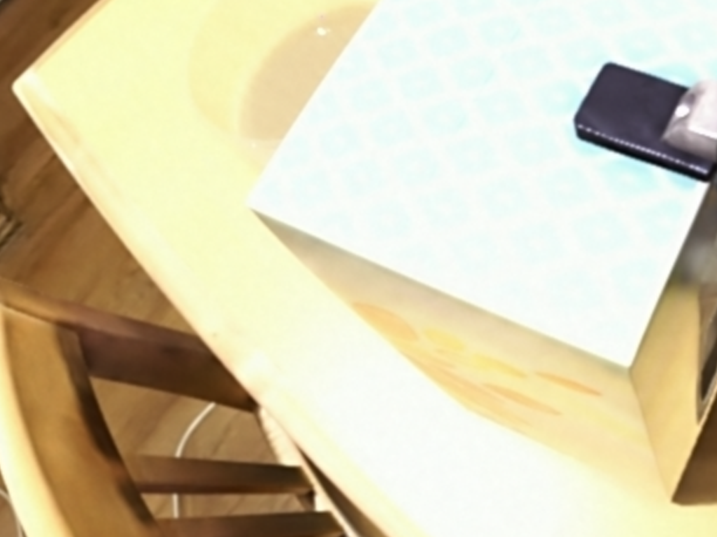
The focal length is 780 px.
> How far off is the tissue box at (606, 375) from whoever took this picture? Report lengths in centimeters. Digits only.
17.6
> Tell me the distance between the camera and the point at (499, 225). Report lengths in centimeters. Digits only.
18.7
> Where along the depth axis is the point at (562, 462), counting from the camera? Report lengths in centimeters. Digits only.
39.0
> What's the distance to the point at (88, 412) from the camera position? Report lengths in centimeters. Digits only.
43.8
> Is the point at (370, 117) out past 35 centimeters from the camera? Answer yes or no.
No
> What is the distance between the camera and the point at (138, 220)? Report lengths in centimeters. Digits only.
52.6
> Identify the one closer to the camera: the point at (182, 234) or the point at (587, 415).
point at (587, 415)
> Straight-line distance, the tissue box at (606, 375) to the point at (182, 234)? Report lengths in centimeters. Digits only.
38.0
